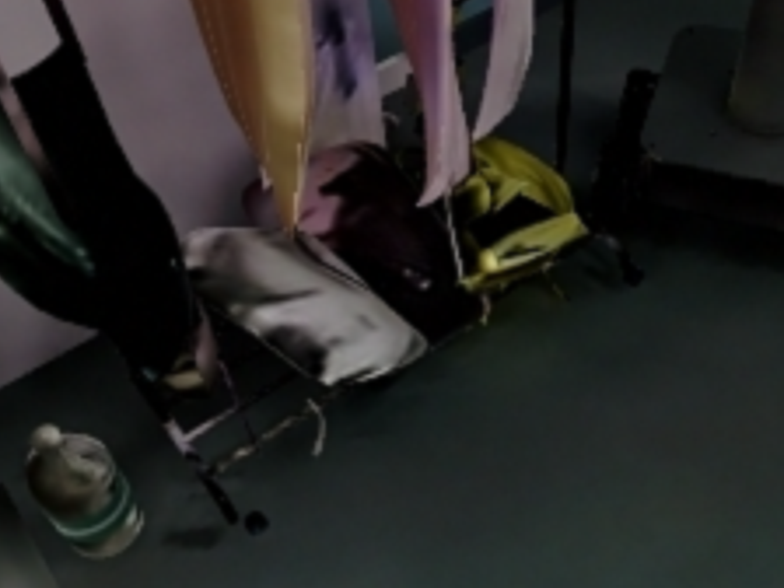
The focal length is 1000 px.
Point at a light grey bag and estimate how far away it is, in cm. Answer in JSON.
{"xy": [239, 271], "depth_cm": 187.1}
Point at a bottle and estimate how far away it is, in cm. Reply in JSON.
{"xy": [64, 477], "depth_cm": 174.4}
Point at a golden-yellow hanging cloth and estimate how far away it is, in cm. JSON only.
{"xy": [257, 22], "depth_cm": 129.1}
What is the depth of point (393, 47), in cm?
269.8
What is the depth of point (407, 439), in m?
2.081
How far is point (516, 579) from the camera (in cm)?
188.2
